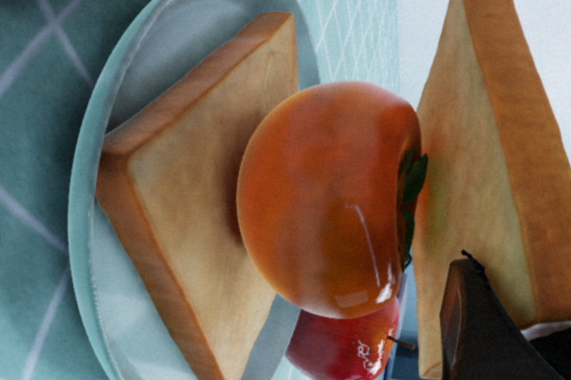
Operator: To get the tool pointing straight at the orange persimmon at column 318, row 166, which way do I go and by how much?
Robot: left 0.048 m / up 0.029 m
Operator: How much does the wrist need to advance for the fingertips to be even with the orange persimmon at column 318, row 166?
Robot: 0.016 m
